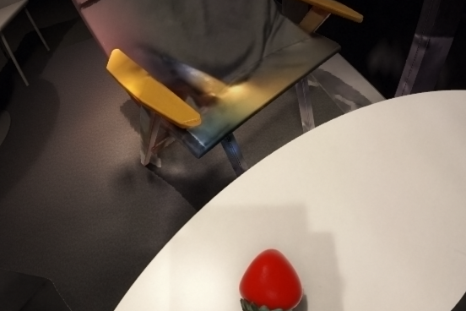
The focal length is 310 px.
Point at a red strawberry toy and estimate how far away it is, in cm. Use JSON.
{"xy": [274, 293], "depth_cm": 19.0}
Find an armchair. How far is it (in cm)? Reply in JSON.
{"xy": [194, 2], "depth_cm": 96.8}
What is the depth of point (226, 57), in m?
1.03
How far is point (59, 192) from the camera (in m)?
1.15
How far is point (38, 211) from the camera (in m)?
1.08
